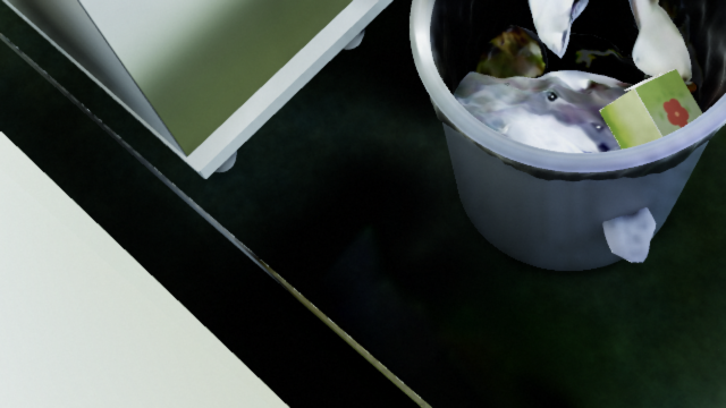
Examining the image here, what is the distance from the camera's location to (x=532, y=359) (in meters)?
0.811

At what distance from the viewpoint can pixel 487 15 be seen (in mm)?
796

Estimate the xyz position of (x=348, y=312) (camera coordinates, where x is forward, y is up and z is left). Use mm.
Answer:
(857, -107, 14)

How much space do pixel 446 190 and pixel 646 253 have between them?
0.805 feet

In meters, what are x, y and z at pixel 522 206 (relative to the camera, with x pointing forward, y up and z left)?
(0.713, -0.002, -0.131)

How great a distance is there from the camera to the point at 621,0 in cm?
79.7

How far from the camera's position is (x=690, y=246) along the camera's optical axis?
835mm

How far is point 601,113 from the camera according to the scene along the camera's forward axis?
0.721 m

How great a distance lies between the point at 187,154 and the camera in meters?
0.811

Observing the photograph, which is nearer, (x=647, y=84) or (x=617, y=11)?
(x=647, y=84)

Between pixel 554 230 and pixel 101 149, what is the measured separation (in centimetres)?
52.5

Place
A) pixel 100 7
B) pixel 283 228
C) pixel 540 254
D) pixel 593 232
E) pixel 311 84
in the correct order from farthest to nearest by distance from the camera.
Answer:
pixel 311 84 → pixel 283 228 → pixel 540 254 → pixel 593 232 → pixel 100 7

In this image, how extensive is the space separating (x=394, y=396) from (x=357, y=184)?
22.8cm

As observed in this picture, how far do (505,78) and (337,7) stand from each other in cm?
19.7

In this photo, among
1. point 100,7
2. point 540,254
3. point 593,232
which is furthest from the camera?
point 540,254

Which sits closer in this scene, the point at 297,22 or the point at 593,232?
the point at 593,232

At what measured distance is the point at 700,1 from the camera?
72.1 centimetres

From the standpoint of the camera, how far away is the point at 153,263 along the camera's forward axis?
91.0cm

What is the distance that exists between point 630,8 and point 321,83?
34.6 centimetres

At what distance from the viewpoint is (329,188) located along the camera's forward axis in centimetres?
91.8

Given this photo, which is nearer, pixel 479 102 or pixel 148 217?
pixel 479 102

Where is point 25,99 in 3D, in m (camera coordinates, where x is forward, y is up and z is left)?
(1.027, 0.124, 0.399)

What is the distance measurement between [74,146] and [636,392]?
0.655 m
